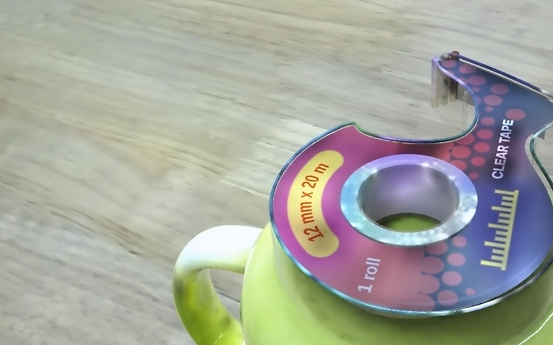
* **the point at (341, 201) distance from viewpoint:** 17.7cm.
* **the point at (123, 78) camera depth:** 41.7cm.
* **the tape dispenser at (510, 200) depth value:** 17.3cm.
